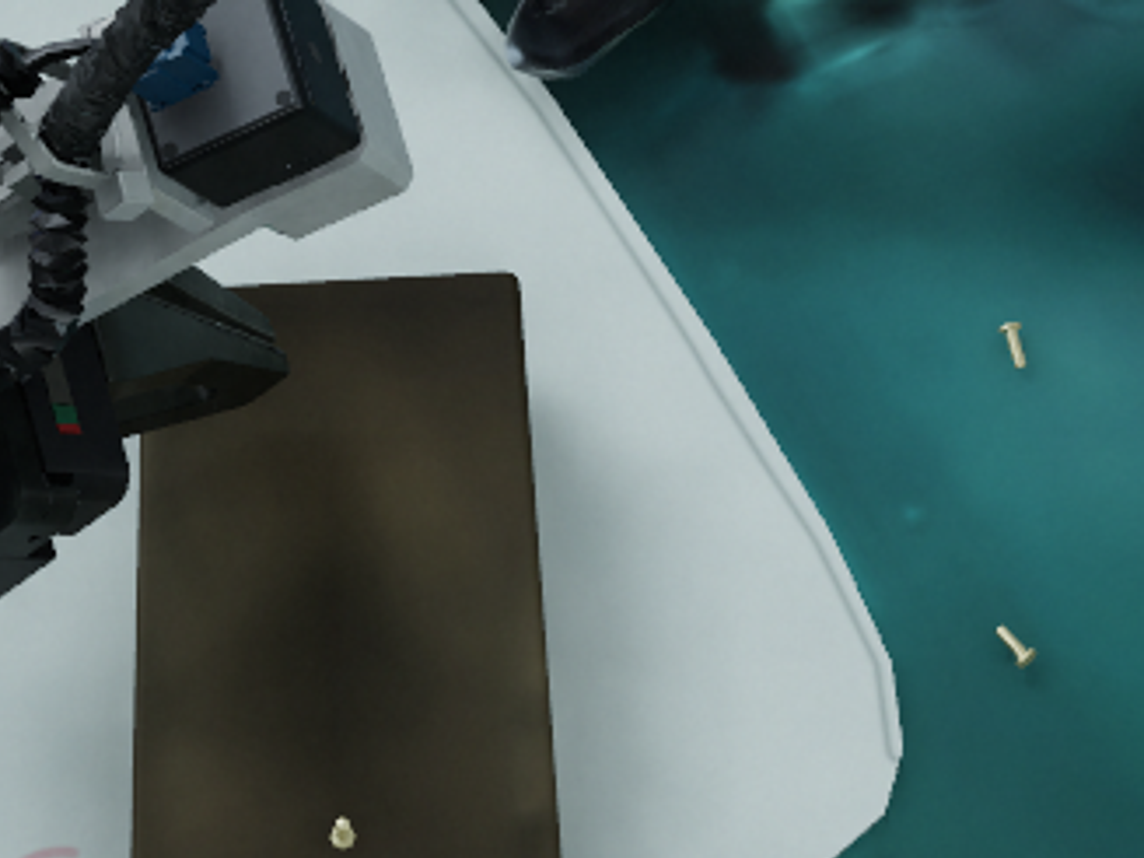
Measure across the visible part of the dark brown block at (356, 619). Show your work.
Real span ≈ 7.7 cm
Edge pixels: (136, 635), (541, 606)
Span in pixels = √((541 − 136)² + (635 − 606)²) = 406 px
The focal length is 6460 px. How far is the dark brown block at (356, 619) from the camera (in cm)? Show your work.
Depth = focal length × real span / span in pixels = 6460 × 7.7 / 406 = 122.5 cm
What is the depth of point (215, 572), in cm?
122.5
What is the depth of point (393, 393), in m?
1.238
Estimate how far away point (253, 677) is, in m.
1.218
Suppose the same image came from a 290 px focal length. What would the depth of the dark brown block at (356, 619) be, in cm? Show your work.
Depth = focal length × real span / span in pixels = 290 × 7.7 / 406 = 5.5 cm
